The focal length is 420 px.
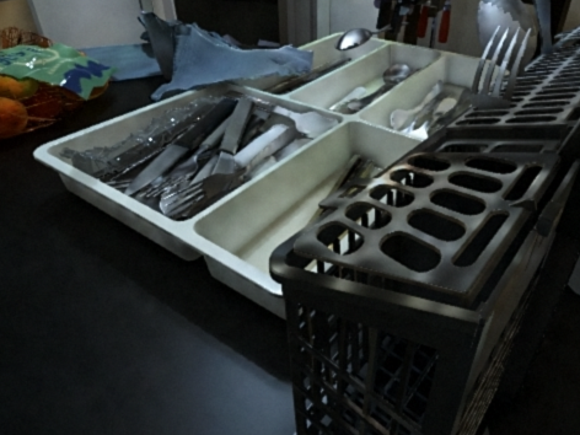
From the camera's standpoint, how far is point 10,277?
0.34 m

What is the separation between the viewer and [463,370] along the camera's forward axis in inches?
4.09

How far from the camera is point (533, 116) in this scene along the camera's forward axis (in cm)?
19.0

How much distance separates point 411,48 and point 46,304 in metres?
0.56

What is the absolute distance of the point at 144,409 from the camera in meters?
0.25

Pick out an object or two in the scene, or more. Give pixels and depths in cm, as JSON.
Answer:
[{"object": "grey dishwasher cutlery basket", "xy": [465, 274], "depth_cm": 10.5}, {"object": "blue towel", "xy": [182, 57], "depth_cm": 53.1}]

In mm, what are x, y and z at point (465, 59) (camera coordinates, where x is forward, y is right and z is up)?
(560, 262, 235)

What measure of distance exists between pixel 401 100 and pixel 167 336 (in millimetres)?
370

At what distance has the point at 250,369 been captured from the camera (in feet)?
0.87

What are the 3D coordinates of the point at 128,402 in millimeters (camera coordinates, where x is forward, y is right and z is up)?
(257, -82, -95)

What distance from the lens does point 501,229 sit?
0.12m

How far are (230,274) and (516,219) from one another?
0.673ft

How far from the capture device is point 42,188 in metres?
0.42

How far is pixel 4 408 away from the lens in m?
0.26
